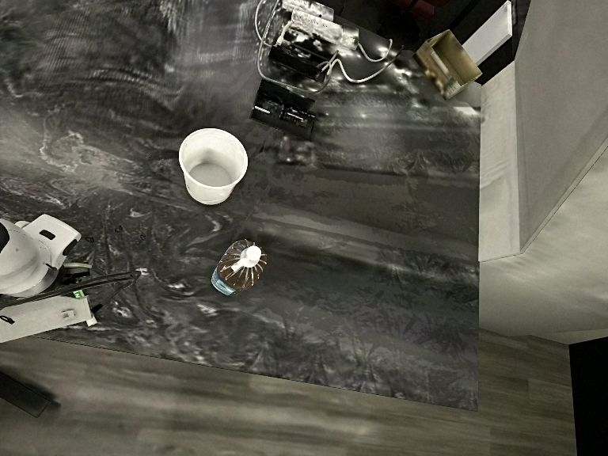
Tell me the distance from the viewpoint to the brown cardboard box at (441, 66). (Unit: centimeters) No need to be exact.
129 centimetres
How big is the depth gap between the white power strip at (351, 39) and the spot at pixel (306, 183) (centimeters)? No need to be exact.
18 centimetres
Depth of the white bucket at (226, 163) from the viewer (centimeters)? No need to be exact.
93 centimetres
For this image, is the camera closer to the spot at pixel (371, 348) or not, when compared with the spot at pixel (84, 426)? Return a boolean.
true
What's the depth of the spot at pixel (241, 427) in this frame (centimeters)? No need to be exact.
167 centimetres
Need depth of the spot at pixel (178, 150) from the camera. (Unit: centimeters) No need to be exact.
93 centimetres
